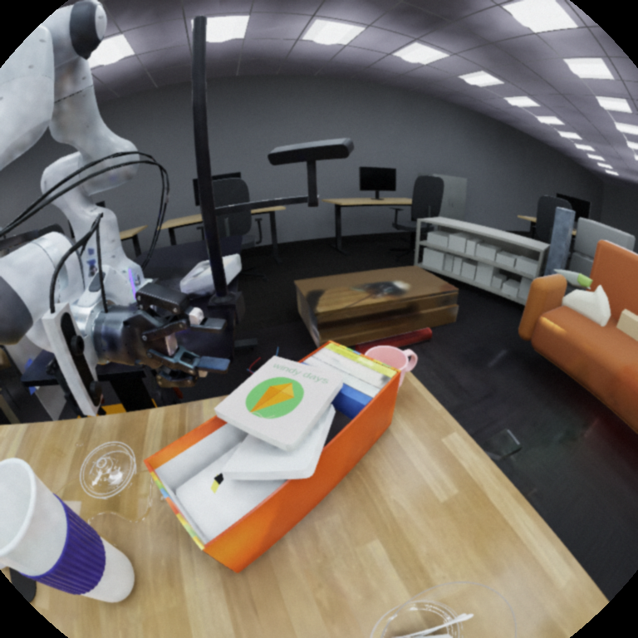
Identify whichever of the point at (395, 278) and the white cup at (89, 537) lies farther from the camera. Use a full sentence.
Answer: Comparing the white cup at (89, 537) and the point at (395, 278), the more distant object is the point at (395, 278).
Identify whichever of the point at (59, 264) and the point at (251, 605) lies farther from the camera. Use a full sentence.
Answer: Comparing the point at (251, 605) and the point at (59, 264), the more distant object is the point at (59, 264).
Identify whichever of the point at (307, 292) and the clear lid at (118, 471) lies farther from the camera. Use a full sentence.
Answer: Comparing the clear lid at (118, 471) and the point at (307, 292), the more distant object is the point at (307, 292).
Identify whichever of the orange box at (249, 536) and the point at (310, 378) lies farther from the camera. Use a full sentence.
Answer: Comparing the point at (310, 378) and the orange box at (249, 536), the more distant object is the point at (310, 378).
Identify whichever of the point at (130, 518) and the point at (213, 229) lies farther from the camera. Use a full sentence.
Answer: Comparing the point at (213, 229) and the point at (130, 518), the more distant object is the point at (213, 229).
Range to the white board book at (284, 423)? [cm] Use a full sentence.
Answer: The white board book at (284, 423) appears at a camera distance of 22.9 cm.
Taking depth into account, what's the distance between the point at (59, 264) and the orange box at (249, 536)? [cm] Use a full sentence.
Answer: The point at (59, 264) and the orange box at (249, 536) sit about 30.9 cm from each other.
